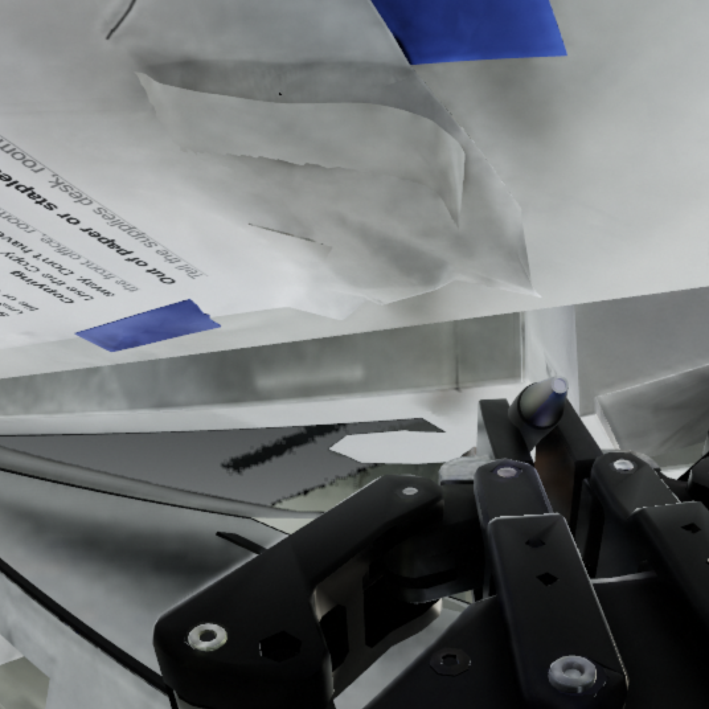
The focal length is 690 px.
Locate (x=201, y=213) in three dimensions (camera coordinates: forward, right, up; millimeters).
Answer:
(148, -34, 31)

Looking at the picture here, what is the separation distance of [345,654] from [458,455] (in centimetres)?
25.6

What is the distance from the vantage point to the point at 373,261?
153mm

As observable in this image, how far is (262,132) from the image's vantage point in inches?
4.45

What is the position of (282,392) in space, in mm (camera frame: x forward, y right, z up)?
(254, -27, -14)

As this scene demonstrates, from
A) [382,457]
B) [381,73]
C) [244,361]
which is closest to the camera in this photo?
[381,73]

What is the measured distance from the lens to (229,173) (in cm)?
13.0

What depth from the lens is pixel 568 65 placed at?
0.099 meters

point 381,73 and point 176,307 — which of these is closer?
point 381,73

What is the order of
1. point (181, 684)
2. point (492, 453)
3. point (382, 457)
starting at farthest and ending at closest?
point (382, 457)
point (492, 453)
point (181, 684)

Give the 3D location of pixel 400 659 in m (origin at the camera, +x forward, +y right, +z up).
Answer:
(0.409, 0.027, -0.195)

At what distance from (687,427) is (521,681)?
1.481 ft

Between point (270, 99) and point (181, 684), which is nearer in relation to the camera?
point (181, 684)

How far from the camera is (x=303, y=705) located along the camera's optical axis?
0.251 feet

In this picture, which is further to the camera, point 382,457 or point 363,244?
point 382,457

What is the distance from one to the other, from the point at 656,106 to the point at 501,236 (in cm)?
3.9

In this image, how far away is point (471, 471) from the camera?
0.134m

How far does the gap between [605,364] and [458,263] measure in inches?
8.78

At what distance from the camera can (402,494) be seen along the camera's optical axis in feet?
0.383

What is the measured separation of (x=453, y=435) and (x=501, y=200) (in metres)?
0.193

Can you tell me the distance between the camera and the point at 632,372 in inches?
13.12

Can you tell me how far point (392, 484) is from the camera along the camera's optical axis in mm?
120

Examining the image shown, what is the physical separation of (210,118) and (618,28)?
6.8cm
